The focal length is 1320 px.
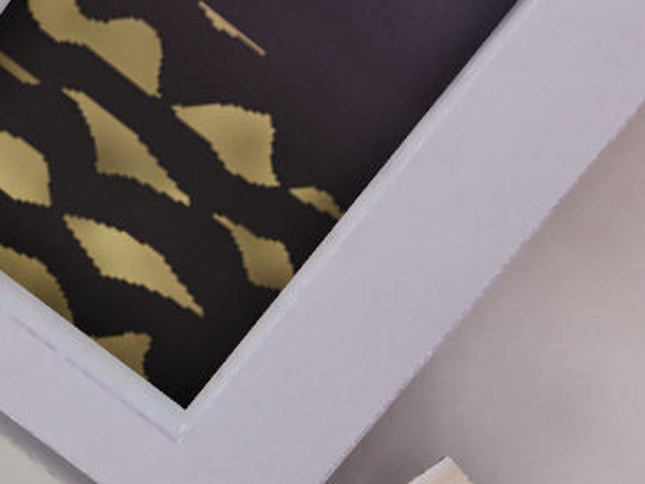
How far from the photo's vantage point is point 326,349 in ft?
0.582

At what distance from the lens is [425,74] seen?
0.184 m

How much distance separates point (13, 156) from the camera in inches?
7.29

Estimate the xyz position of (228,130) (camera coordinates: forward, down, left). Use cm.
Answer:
(18.5, -1.6, 1.3)

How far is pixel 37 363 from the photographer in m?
0.177

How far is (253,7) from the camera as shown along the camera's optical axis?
0.596 feet

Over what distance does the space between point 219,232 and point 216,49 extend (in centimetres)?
2.6

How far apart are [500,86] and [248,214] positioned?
0.041 m

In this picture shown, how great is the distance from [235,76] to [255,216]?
2.0cm

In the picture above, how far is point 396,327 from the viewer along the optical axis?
17.7 centimetres

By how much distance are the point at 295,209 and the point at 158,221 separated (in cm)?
2.0

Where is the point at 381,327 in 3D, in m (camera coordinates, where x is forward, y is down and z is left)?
(0.177, 0.011, -0.008)

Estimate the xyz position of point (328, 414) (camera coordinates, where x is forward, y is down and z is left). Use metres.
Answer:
(0.179, 0.023, -0.001)

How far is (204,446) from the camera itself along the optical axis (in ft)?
0.590

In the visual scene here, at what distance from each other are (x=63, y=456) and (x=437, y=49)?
7.6cm

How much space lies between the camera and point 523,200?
0.174 metres

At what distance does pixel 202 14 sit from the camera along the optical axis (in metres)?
0.182
